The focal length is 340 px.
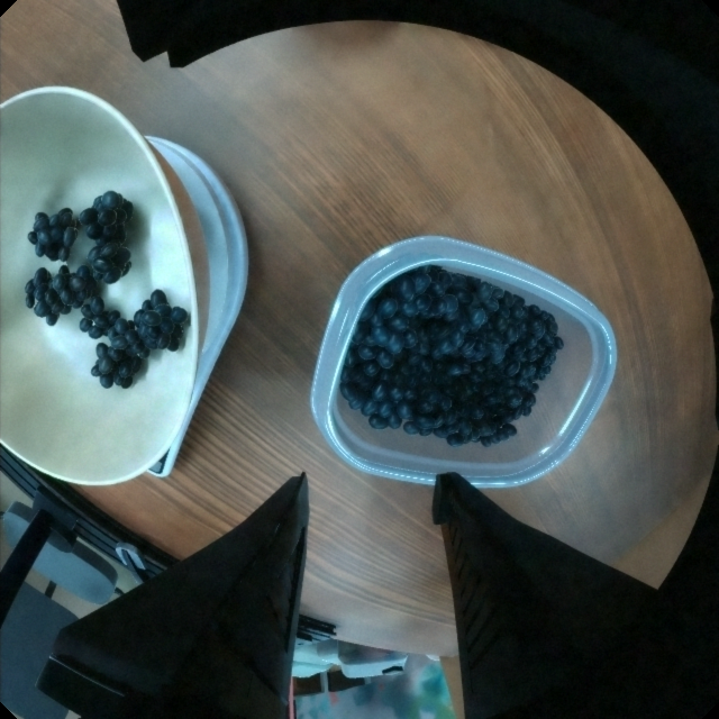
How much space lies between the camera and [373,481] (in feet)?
0.88

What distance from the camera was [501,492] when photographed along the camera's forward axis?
11.64 inches

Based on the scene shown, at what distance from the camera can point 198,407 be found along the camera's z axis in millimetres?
223

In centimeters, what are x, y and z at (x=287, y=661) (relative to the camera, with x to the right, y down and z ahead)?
(-1.8, 7.3, 5.9)

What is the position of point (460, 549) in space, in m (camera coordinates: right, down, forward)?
(0.026, 0.049, 0.076)

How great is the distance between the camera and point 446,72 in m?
0.15

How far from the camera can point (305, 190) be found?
0.17 metres

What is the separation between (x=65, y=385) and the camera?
14.8cm

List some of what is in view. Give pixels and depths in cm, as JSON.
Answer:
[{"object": "clear plastic container", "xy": [540, 436], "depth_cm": 19.5}]

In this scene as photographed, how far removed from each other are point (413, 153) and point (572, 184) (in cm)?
11.7

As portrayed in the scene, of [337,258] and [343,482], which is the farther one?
[343,482]

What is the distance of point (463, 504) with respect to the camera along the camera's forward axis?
2.76 inches

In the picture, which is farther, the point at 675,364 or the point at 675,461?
the point at 675,461

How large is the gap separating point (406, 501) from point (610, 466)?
0.838ft

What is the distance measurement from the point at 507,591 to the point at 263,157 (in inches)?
8.20

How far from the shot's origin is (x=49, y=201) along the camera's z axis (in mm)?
117

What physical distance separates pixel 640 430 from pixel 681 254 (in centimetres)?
20.3
